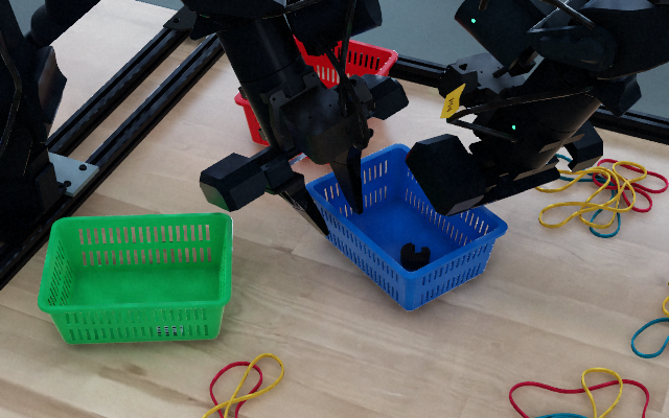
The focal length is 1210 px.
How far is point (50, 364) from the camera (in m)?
1.00
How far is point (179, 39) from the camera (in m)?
1.37
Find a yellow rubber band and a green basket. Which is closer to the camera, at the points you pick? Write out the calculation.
Yellow rubber band: at (560, 204), depth ≈ 114.8 cm
Green basket: at (200, 309), depth ≈ 98.1 cm
Compare the depths: 98.1 < 114.8
Closer: green basket
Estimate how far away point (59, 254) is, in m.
1.04
